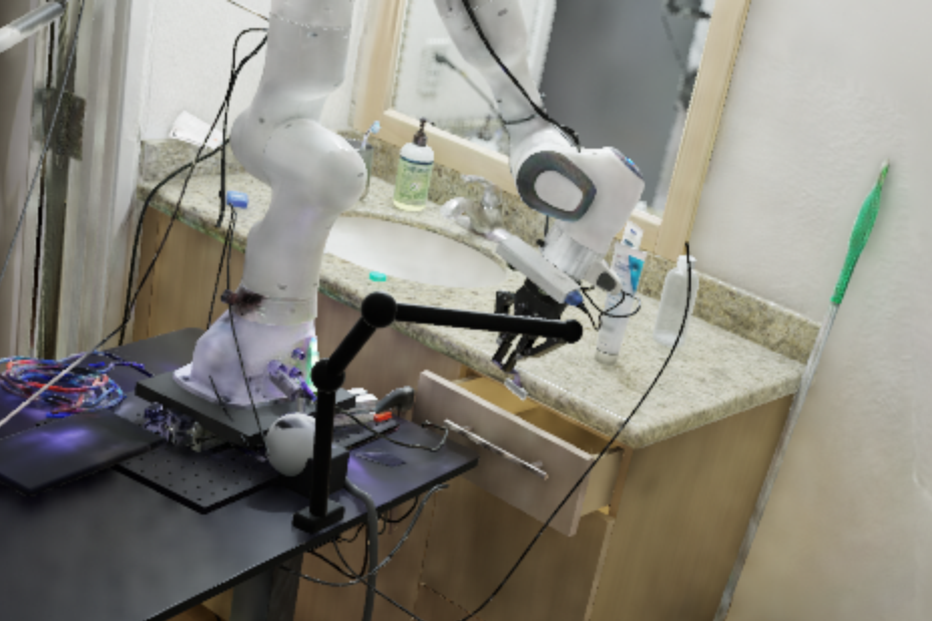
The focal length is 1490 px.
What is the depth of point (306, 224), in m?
2.06
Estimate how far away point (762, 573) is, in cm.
281.1
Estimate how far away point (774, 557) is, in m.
2.79
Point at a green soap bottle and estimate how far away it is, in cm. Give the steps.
Pixel: (408, 183)
Edges: (407, 210), (419, 146)
Size in the image = sqrt((419 - 407)**2 + (210 - 146)**2) = 65 px
Real size ~ 12.8 cm
Depth = focal length * real size / size in the image = 1490 * 12.8 / 65 = 293.4 cm
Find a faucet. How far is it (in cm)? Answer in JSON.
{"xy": [487, 220], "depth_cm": 291.4}
